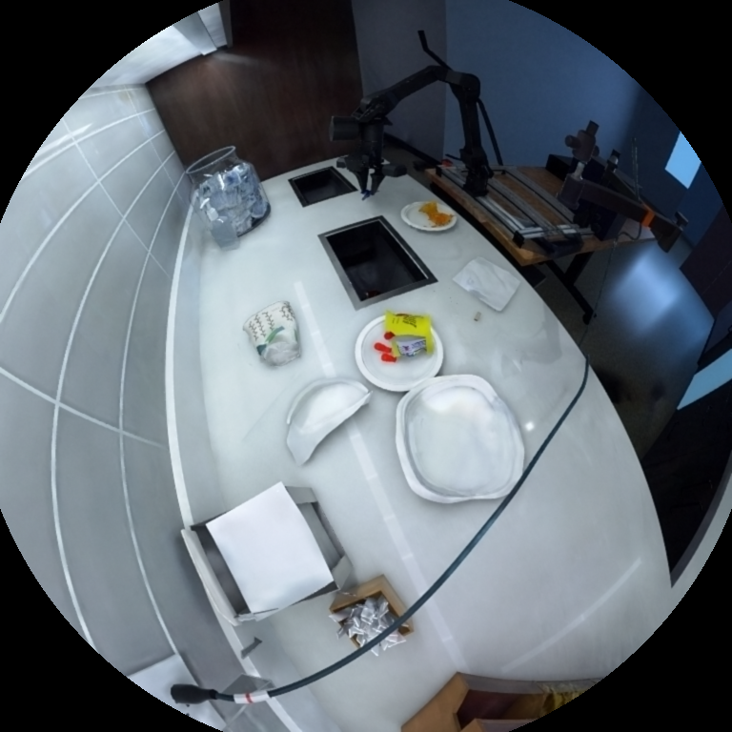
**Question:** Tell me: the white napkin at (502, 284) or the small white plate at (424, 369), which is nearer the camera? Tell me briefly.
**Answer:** The small white plate, it seems.

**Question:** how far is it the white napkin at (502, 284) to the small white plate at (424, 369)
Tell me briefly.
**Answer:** 27.7 cm or so.

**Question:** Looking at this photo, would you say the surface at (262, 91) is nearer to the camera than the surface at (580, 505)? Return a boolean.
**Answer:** False

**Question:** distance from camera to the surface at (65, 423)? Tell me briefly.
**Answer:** It's 15.0 cm away.

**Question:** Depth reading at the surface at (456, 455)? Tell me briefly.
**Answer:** Somewhere near 38.1 cm.

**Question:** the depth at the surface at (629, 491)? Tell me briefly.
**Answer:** I'd estimate 29.9 cm.

